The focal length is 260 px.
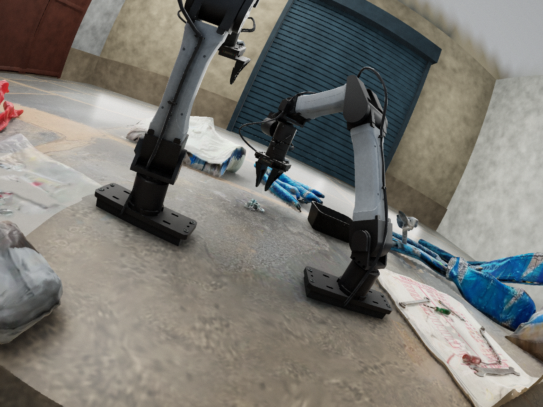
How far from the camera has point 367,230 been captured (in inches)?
17.19

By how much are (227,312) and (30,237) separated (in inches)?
11.91

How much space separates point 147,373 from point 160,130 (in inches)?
13.46

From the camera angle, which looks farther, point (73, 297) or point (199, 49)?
point (199, 49)

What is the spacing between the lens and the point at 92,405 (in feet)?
0.414

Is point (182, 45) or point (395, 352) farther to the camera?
point (395, 352)

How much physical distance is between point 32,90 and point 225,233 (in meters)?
1.995

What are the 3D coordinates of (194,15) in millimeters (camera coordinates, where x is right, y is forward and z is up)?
(-109, 283, 265)

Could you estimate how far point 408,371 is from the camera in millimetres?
318

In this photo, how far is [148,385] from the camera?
0.175m

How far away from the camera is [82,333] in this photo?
184 mm

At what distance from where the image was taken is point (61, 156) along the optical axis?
496 mm

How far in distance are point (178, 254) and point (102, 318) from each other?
191 mm

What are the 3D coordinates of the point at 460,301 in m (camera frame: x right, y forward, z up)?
(0.745, 0.770, -0.388)

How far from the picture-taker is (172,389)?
18.3 centimetres

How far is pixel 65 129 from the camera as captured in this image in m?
0.661

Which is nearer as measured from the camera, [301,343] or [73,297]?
[73,297]
